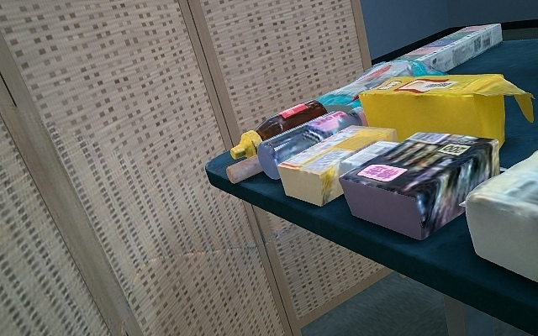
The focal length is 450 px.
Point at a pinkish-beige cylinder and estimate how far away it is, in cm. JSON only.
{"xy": [232, 172], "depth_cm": 59.6}
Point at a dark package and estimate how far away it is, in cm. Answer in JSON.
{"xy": [415, 186], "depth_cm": 37.3}
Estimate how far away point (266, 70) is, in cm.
115.8
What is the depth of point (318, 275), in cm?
138.3
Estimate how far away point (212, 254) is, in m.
1.063
